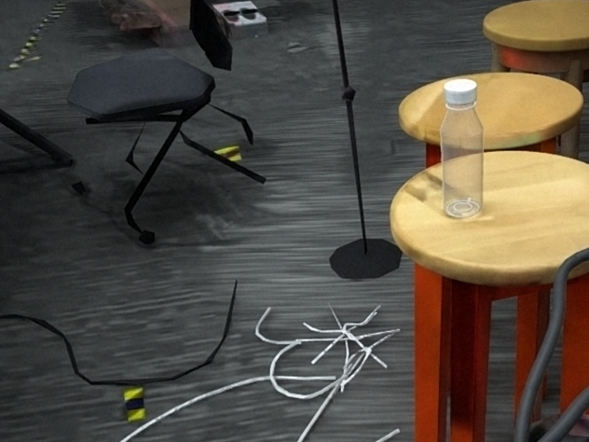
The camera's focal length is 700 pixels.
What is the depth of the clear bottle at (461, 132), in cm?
90.8
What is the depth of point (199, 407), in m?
1.605
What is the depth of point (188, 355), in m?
1.754
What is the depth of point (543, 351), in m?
0.245
